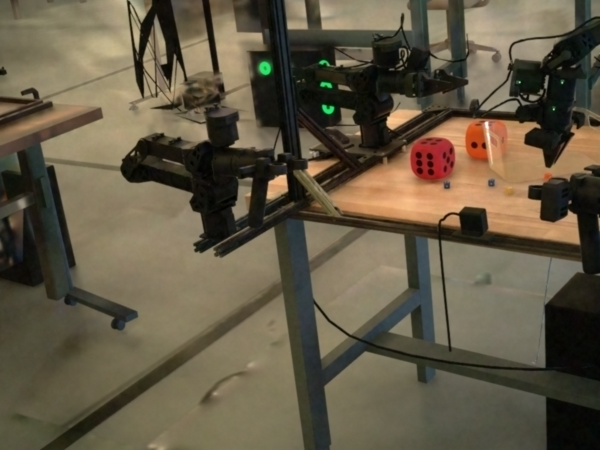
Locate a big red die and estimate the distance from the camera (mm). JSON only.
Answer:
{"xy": [441, 154], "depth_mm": 2183}

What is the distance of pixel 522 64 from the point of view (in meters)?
1.934

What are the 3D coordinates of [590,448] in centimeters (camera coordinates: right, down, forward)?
(75.7, 58.3, 248.2)

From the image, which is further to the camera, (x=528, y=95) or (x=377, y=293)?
(x=377, y=293)

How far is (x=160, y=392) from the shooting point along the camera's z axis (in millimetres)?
3104

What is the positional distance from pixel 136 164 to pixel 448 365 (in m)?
1.009

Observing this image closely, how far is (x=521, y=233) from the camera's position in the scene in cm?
187.6

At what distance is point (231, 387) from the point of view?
10.126 ft

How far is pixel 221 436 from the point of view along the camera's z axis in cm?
283.5

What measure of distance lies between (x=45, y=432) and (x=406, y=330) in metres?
1.245

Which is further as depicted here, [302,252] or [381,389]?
[381,389]

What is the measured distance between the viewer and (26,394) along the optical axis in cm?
318.7

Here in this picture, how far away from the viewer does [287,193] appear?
2200 mm

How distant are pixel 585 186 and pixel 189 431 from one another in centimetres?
175.5

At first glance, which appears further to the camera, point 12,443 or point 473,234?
point 12,443

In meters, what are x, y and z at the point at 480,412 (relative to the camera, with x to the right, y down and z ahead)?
(0.530, 0.553, 2.802)

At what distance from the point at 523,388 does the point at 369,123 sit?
0.767 metres

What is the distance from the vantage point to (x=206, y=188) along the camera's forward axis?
1.883 meters
